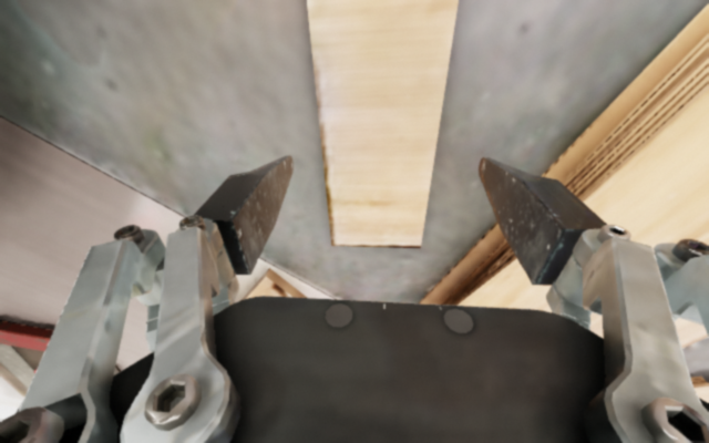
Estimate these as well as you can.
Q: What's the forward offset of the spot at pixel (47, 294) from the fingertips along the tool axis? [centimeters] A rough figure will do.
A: The spot at pixel (47, 294): 3 cm.
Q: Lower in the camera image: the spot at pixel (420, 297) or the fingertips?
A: In the camera image, the spot at pixel (420, 297) appears lower than the fingertips.
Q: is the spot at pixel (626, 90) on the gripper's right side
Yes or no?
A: Yes.
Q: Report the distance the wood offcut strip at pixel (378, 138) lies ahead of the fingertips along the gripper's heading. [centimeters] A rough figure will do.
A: 3 cm or so.
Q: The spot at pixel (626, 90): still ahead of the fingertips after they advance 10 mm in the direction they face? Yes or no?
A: Yes.
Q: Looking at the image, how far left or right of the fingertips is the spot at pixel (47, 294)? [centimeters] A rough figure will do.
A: About 30 cm left, I think.
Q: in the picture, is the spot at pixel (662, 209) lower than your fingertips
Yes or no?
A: Yes.
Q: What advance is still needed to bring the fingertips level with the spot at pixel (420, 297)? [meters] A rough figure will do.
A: Around 0.03 m to go.
